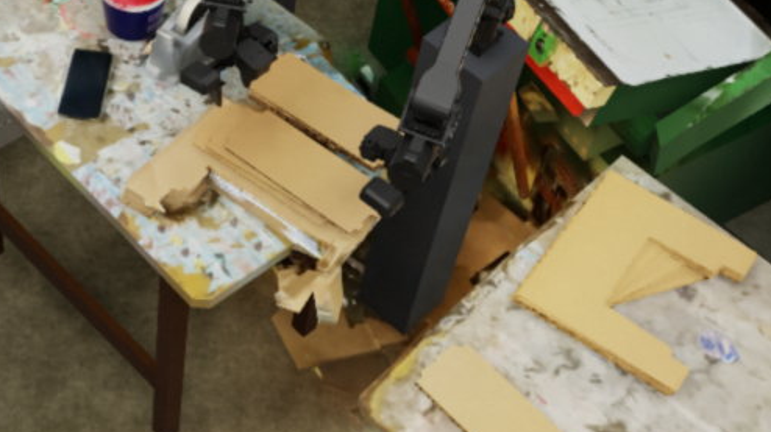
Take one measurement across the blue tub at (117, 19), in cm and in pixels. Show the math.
Actual size: about 10.5 cm
Edge pixels: (104, 14), (162, 16)
Size in pixels = sqrt((162 - 104)^2 + (16 - 14)^2) = 58 px
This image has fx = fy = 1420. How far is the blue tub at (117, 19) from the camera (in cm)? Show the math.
Distance = focal length * actual size / size in pixels = 1420 * 10.5 / 58 = 257.1 cm
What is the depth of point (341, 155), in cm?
255.9
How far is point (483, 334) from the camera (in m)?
2.374
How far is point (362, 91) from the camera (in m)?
3.616
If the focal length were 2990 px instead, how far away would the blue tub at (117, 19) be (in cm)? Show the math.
Distance = focal length * actual size / size in pixels = 2990 * 10.5 / 58 = 541.3 cm
